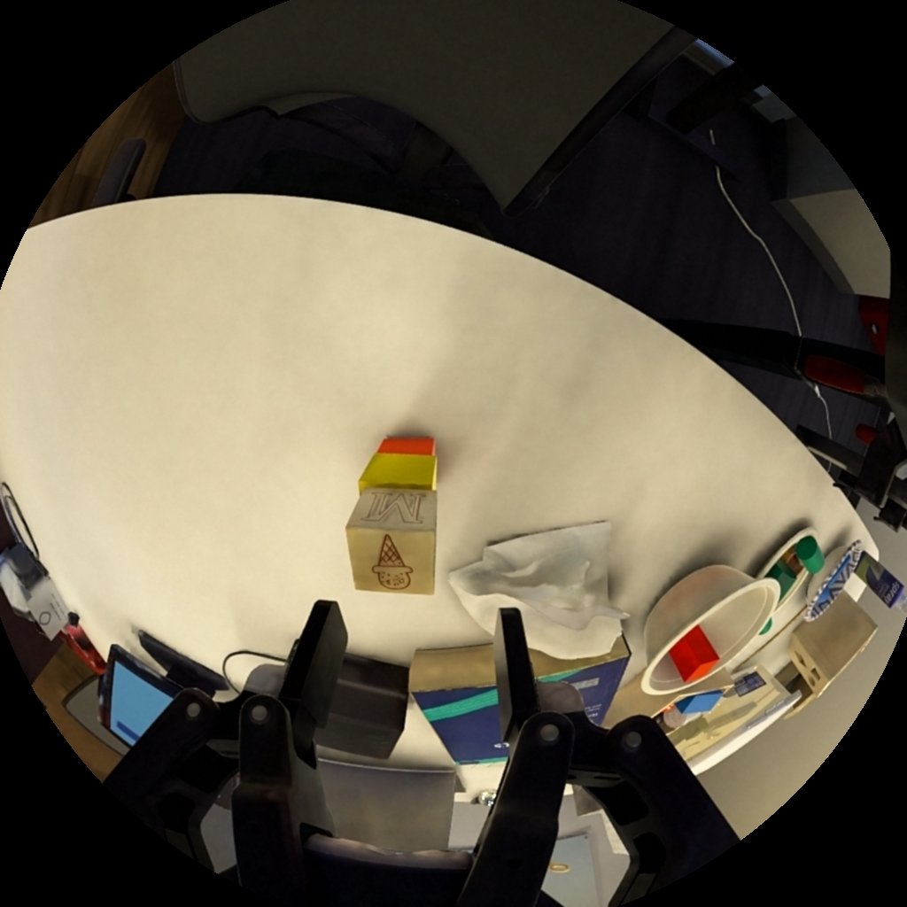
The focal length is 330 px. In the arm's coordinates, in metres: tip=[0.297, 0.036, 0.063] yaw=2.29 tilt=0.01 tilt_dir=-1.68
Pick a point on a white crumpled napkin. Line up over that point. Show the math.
White crumpled napkin: at (562, 573)
Spot straight below the gripper: (421, 586)
Error right in the image ≈ 0.091 m
Error up in the image ≈ -0.077 m (as if seen from straight overhead; perspective puts the point's pixel above the landing spot)
Image right, in the arm's axes = (cos(yaw), sin(yaw)) = (cos(2.29), sin(2.29)) = (-0.659, 0.752)
Image up, in the arm's axes = (-sin(yaw), cos(yaw)) = (-0.752, -0.659)
Move = error right × image right + error up × image up = 0.091 × (-0.659, 0.752) + (-0.077) × (-0.752, -0.659) = (-0.002, 0.119) m
Goal = tip + move = (0.297, 0.036) + (-0.002, 0.119) = (0.295, 0.155) m
Length of the move = √((-0.002)² + 0.119²) = 0.119 m
Lined up before the move (within 0.02 m)? 0.119 ≥ 0.02, so no
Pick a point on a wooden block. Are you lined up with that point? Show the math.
Wooden block: at (381, 558)
Spot straight below the gripper: (421, 586)
Error right in the image ≈ -0.013 m
Error up in the image ≈ 0.013 m
Image right, in the arm's axes = (cos(yaw), sin(yaw)) = (cos(2.29), sin(2.29)) = (-0.659, 0.752)
Image up, in the arm's axes = (-sin(yaw), cos(yaw)) = (-0.752, -0.659)
Move = error right × image right + error up × image up = -0.013 × (-0.659, 0.752) + 0.013 × (-0.752, -0.659) = (-0.001, -0.018) m
Goal = tip + move = (0.297, 0.036) + (-0.001, -0.018) = (0.296, 0.018) m
Length of the move = √((-0.001)² + (-0.018)²) = 0.018 m
Lined up (within 0.02 m)? 0.018 < 0.02, so yes
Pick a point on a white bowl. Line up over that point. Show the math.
White bowl: at (720, 616)
Spot straight below the gripper: (421, 586)
Error right in the image ≈ 0.293 m
Error up in the image ≈ -0.162 m
Image right, in the arm's axes = (cos(yaw), sin(yaw)) = (cos(2.29), sin(2.29)) = (-0.659, 0.752)
Image up, in the arm's axes = (-sin(yaw), cos(yaw)) = (-0.752, -0.659)
Move = error right × image right + error up × image up = 0.293 × (-0.659, 0.752) + (-0.162) × (-0.752, -0.659) = (-0.071, 0.327) m
Goal = tip + move = (0.297, 0.036) + (-0.071, 0.327) = (0.226, 0.363) m
Length of the move = √((-0.071)² + 0.327²) = 0.335 m
Lined up before the move (within 0.02 m)? 0.335 ≥ 0.02, so no
